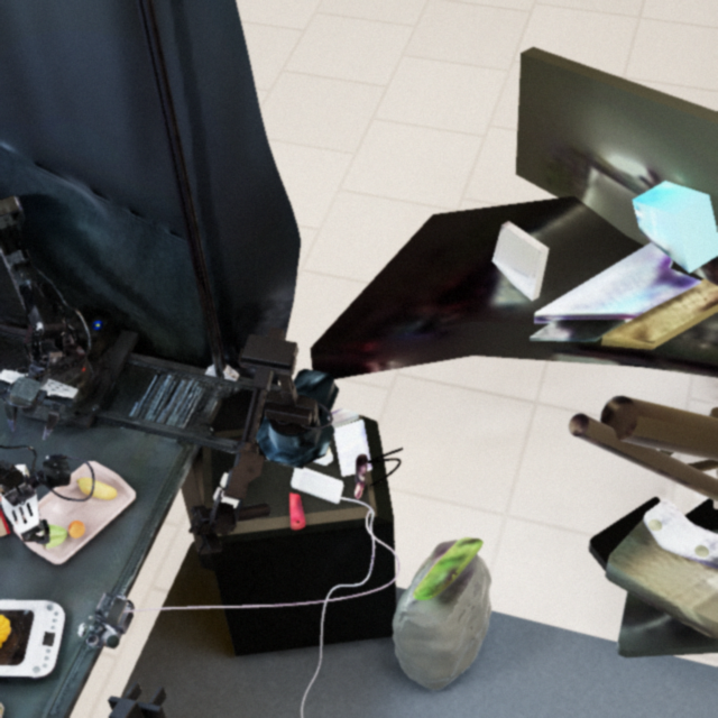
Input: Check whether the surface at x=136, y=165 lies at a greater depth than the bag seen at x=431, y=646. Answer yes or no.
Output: no
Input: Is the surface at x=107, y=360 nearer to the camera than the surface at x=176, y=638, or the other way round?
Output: the surface at x=107, y=360
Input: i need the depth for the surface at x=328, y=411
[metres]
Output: approx. 2.40 m
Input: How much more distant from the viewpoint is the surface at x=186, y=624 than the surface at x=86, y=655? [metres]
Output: approx. 0.88 m
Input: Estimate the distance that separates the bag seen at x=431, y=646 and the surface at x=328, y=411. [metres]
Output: approx. 0.70 m
